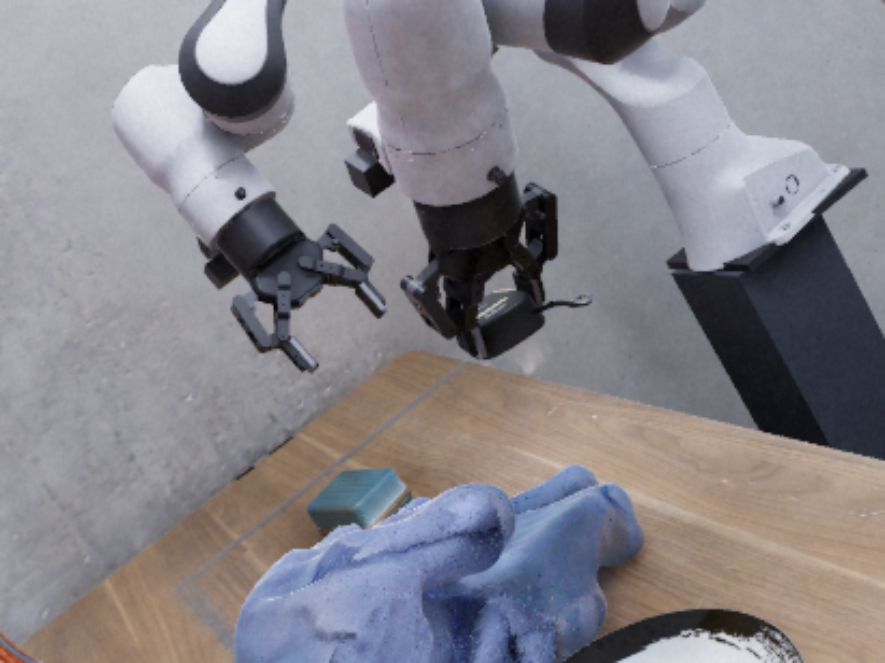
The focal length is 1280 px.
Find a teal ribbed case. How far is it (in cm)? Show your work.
Position in the image: (371, 487)
Opposite edges: (325, 529), (387, 467)
Span in pixels = √((387 − 325)² + (529 − 467)²) = 88 px
Physical span ≈ 10.4 cm
Depth = focal length × physical span / span in pixels = 1280 × 10.4 / 88 = 151.3 cm
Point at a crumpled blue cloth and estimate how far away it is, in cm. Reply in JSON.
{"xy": [343, 621], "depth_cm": 93.3}
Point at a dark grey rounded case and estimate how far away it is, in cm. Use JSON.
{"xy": [500, 311], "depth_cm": 99.9}
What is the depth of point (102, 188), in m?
1.782
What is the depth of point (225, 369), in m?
1.867
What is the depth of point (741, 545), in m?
1.026
